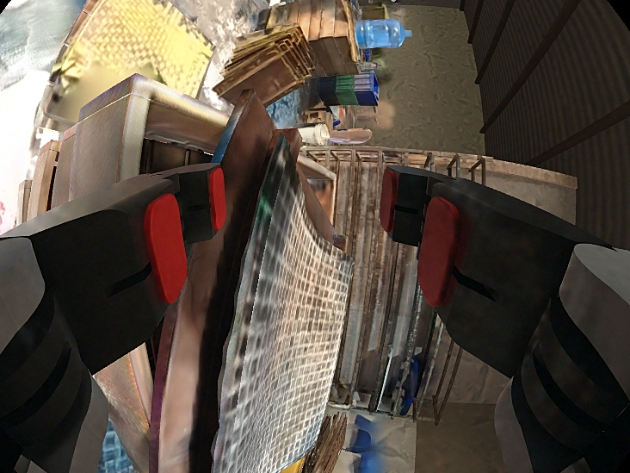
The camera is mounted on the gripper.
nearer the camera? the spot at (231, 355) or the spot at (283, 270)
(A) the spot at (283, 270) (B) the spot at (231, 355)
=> B
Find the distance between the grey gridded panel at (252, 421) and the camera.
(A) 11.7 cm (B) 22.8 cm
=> B
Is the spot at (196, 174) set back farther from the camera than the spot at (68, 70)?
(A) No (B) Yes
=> A
